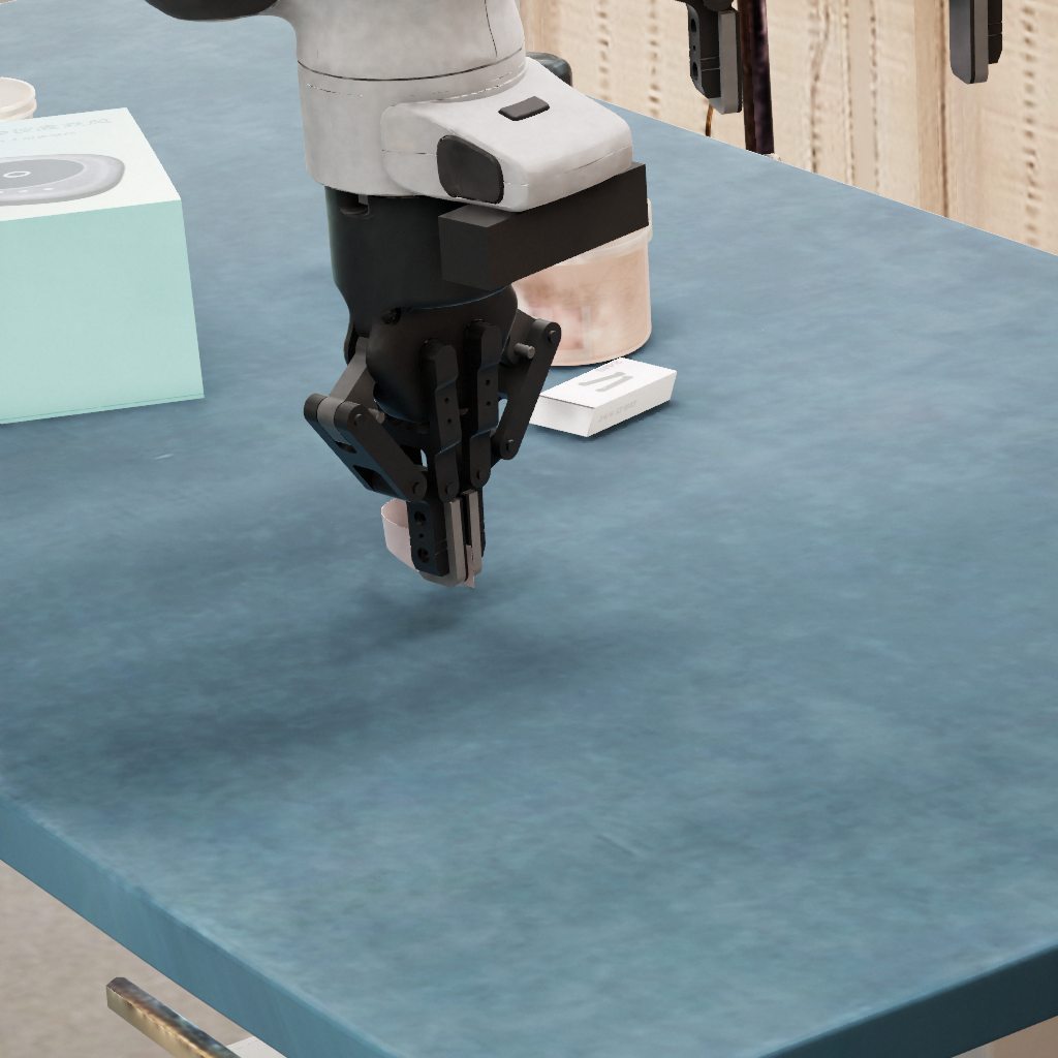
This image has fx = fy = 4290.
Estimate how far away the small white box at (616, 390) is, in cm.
200.6
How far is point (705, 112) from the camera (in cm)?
312.3
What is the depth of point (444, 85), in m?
1.614
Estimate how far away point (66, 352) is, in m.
1.972
